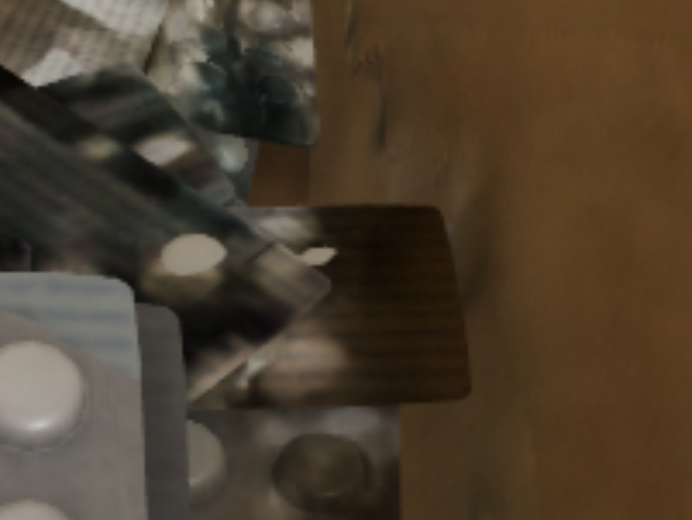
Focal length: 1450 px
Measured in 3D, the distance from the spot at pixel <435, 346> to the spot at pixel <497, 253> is 0.026m.
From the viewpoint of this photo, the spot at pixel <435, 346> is 0.167m away.
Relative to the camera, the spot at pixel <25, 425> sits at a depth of 0.121m.
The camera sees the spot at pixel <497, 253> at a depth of 0.188m.
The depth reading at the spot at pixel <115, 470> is 0.123m.
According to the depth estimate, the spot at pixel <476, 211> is 0.199m from the camera.
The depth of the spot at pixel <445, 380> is 0.163m.
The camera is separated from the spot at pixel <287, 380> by 0.162m.
